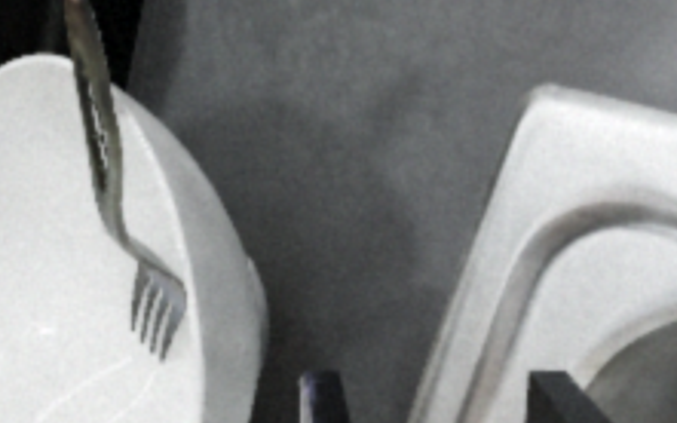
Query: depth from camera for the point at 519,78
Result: 25.2 centimetres
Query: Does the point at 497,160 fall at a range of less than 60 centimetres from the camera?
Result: yes
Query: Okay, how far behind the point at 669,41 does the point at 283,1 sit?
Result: 9.1 centimetres
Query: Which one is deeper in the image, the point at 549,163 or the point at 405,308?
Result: the point at 405,308
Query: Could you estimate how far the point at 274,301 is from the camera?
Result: 31.9 centimetres
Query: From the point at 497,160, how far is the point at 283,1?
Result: 10.3 centimetres
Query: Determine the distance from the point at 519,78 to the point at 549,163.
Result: 2.7 centimetres
